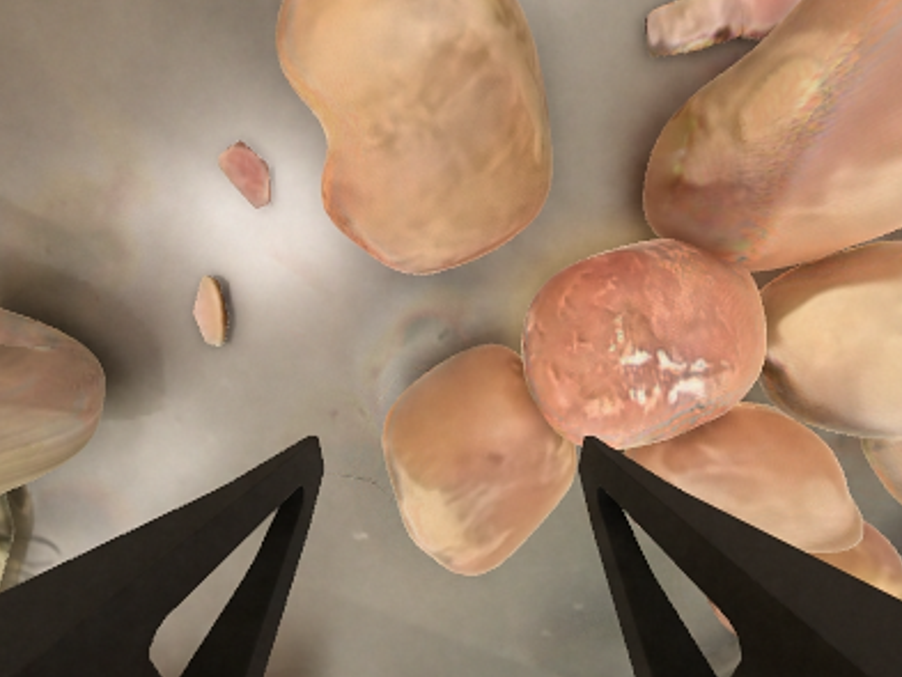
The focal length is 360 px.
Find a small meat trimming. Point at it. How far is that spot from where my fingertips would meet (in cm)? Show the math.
Where the fingertips would meet: at (451, 452), depth ~ 11.4 cm
Small meat trimming: at (214, 306), depth ~ 26.6 cm
Forward = object depth - fingertip depth = 26.6 - 11.4 = 15.2 cm
Right of the fingertips ~ -17.6 cm
Down from the fingertips ~ -5.7 cm
Total distance = sqrt(forward**2 + right**2 + down**2) = sqrt(15.2**2 + (-17.6)**2 + (-5.7)**2) = 23.9 cm
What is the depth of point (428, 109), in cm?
14.2
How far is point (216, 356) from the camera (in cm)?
29.3
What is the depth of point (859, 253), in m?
0.210
